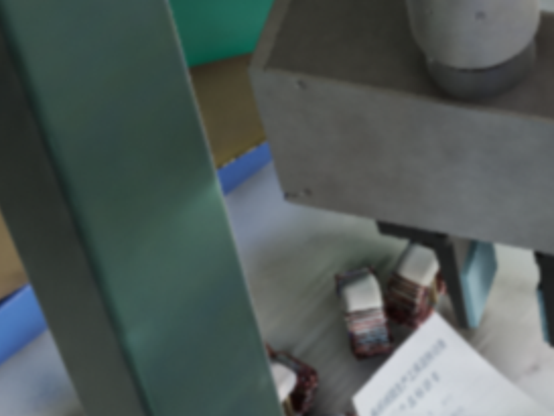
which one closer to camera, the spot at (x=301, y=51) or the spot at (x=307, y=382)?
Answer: The spot at (x=301, y=51).
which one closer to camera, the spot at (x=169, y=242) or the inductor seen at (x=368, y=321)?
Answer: The spot at (x=169, y=242).
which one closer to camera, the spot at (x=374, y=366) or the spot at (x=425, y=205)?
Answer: The spot at (x=425, y=205).
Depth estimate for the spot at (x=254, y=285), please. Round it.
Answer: 43 inches.
